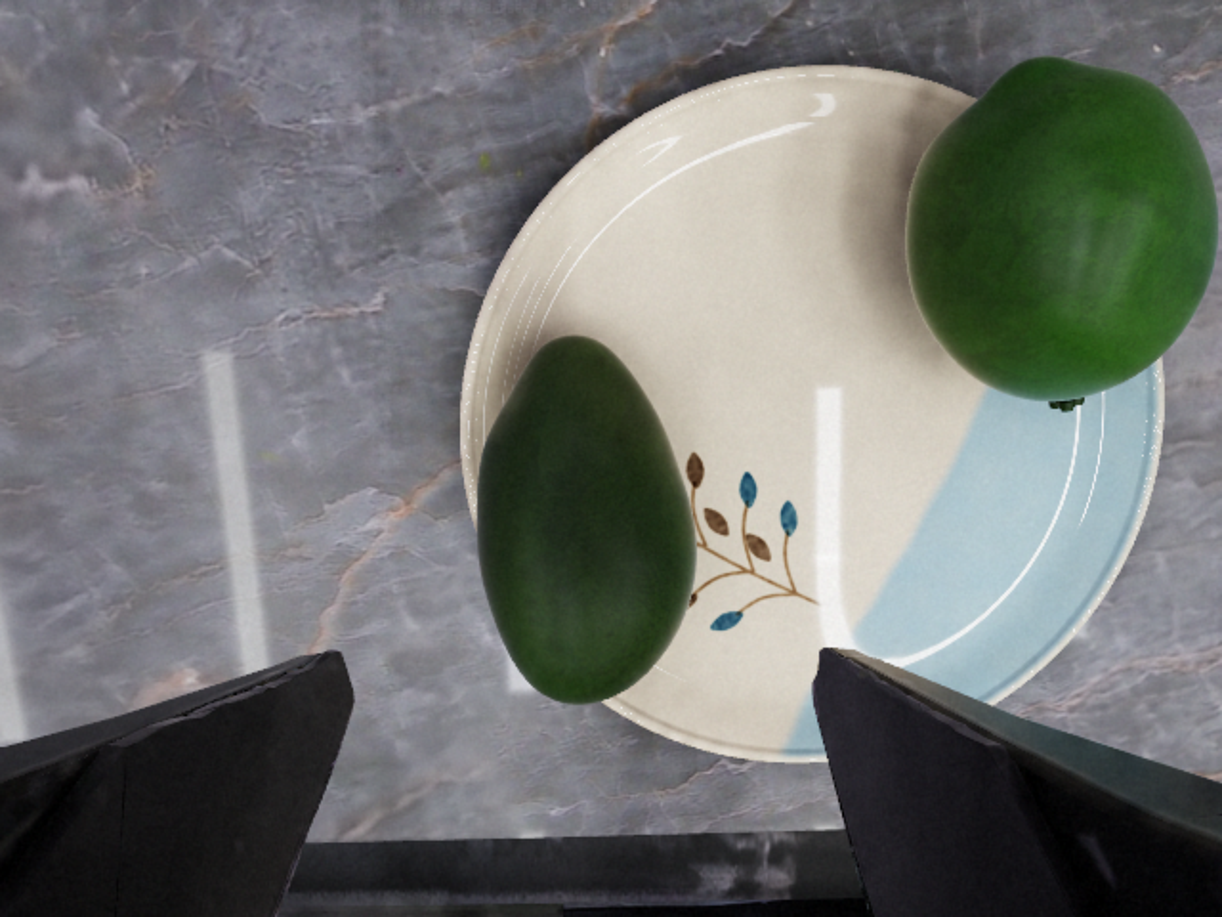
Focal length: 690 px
Prompt: Jaw opening for the dark green avocado located at column 590, row 635? Tell me briefly.
Response: roughly 5.6 cm

Prompt: Depth reading at the large green fruit located at column 1053, row 188? Tell me briefly.
Response: Looks like 14.7 cm.

Prompt: Could you tell me how long the dark green avocado located at column 590, row 635 is in the real world? Tell me briefly.
Response: around 8.8 cm

